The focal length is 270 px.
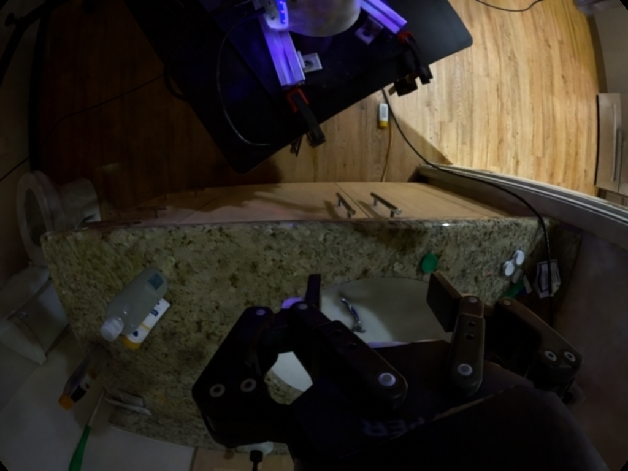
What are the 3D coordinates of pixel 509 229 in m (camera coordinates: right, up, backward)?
(0.378, 0.011, -0.419)

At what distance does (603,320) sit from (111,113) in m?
1.972

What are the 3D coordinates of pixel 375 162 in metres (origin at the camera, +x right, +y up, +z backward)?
(0.286, 0.340, -1.181)

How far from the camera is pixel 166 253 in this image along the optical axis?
400 mm

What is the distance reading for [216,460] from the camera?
0.454 m

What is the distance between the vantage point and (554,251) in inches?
16.92

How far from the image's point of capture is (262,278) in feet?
1.384

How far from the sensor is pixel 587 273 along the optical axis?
0.339 m

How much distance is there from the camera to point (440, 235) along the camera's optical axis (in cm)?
41.4

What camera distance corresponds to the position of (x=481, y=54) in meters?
1.001

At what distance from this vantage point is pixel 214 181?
1170mm

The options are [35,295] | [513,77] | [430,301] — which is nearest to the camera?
[430,301]

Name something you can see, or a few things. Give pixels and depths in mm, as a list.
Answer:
- toilet seat [30, 248]: 788 mm
- toilet tank lid [40, 356]: 565 mm
- plastic bottle [131, 306]: 304 mm

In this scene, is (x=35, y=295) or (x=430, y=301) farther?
(x=35, y=295)

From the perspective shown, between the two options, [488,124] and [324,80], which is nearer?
[324,80]

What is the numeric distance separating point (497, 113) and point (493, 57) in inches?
13.09

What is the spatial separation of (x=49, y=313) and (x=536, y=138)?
270.8 centimetres

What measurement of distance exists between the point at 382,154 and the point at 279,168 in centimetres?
48.0
